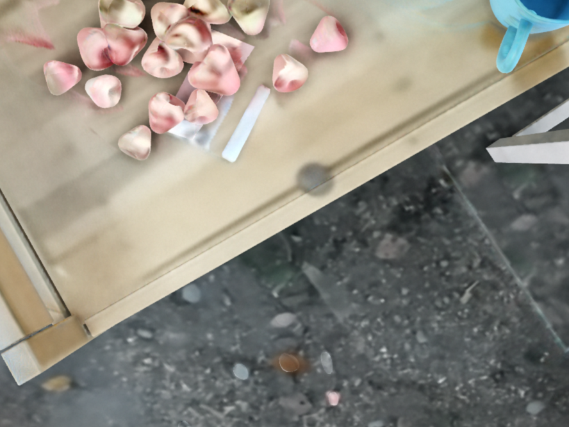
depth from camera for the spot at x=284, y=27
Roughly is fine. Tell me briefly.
The camera is 63 centimeters from the spot at x=284, y=27.

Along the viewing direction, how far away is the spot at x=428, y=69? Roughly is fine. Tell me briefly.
It's 62 centimeters away.

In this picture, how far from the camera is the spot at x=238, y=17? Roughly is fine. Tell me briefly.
Depth: 61 centimeters.

